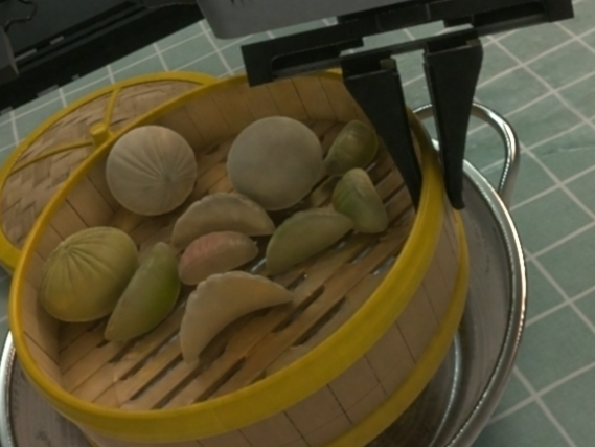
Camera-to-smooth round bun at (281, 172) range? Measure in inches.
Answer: 15.6 inches.
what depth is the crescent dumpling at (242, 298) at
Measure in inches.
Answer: 14.7 inches.
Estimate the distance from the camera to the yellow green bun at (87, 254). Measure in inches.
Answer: 15.8 inches.
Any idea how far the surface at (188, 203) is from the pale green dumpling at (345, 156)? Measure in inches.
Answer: 3.9 inches.
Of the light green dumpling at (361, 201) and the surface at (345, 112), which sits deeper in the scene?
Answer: The surface at (345, 112).
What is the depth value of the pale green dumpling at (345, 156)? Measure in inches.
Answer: 16.4 inches.
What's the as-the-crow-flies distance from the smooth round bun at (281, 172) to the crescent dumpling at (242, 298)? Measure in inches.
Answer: 2.6 inches.
